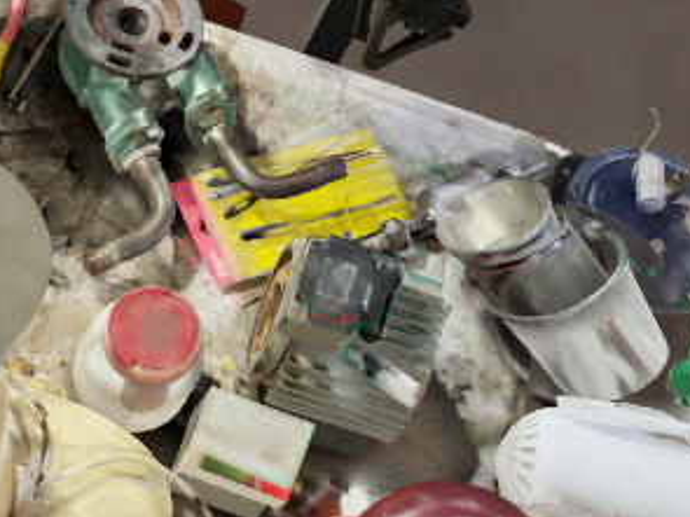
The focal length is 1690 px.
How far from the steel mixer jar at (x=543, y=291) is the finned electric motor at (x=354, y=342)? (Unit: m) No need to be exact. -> About 0.2 m.
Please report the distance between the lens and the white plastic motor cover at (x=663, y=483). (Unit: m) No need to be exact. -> About 1.4 m.
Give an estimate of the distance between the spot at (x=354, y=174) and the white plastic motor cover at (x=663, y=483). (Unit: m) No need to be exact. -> About 0.4 m.
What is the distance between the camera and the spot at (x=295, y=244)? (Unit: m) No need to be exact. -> About 1.4 m.
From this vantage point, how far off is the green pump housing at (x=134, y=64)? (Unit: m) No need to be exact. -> About 1.4 m.
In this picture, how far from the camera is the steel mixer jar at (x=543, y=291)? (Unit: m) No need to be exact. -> About 1.4 m.
